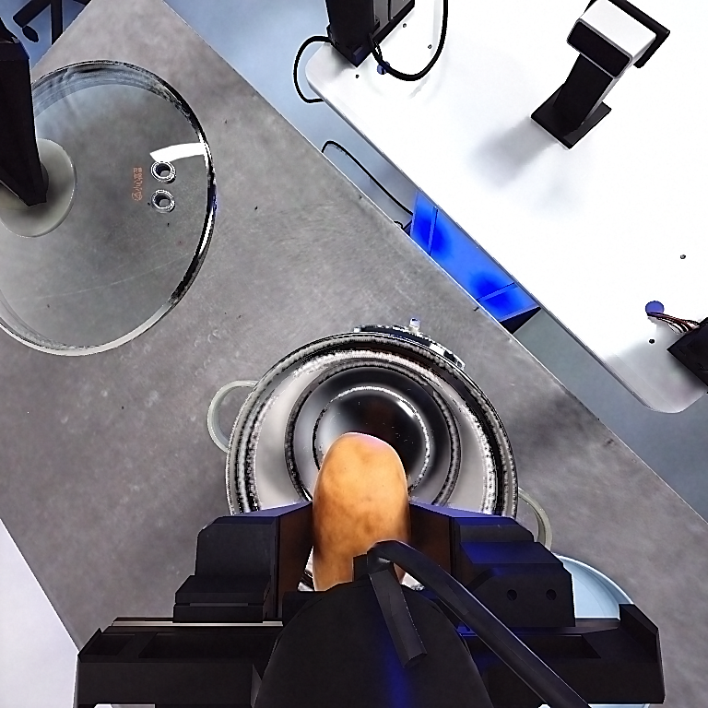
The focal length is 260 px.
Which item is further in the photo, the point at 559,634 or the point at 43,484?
the point at 43,484

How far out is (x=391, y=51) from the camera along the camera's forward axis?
356 mm

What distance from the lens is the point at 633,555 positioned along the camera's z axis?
293mm

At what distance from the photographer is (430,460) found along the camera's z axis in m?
0.283

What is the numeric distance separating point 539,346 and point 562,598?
3.794 ft

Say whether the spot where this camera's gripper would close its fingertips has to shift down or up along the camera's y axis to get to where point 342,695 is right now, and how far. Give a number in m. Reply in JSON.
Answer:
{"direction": "up", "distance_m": 0.037}

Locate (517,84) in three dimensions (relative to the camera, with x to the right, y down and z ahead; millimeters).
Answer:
(211, -347, 329)

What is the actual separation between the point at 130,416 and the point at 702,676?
0.775 meters

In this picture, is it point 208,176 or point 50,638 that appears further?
point 50,638

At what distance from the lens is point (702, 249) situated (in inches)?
11.49

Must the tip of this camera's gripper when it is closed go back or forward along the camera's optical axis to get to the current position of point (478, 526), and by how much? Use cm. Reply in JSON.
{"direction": "back", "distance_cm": 7.3}

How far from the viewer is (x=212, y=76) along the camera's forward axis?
1.325ft

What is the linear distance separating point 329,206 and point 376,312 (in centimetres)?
16.8

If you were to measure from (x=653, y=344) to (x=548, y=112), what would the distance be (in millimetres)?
307

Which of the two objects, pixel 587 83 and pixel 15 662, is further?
pixel 15 662

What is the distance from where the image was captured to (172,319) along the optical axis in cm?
39.0

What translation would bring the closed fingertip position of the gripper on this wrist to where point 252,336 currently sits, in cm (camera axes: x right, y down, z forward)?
(-15.2, -12.2, 20.6)

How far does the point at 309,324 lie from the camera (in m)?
0.360

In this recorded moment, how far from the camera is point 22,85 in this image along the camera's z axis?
0.425ft

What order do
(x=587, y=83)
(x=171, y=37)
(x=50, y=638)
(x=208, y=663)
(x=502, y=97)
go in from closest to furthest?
(x=208, y=663)
(x=587, y=83)
(x=502, y=97)
(x=50, y=638)
(x=171, y=37)

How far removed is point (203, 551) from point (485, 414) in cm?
19.6

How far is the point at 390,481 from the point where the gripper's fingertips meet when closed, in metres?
0.049

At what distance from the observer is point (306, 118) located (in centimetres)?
120.2

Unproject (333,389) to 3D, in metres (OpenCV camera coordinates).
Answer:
(-0.025, 0.042, 0.303)

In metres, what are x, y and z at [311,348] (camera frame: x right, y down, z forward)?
(-0.038, -0.004, 0.223)

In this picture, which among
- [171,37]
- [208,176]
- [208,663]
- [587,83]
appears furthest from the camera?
[171,37]
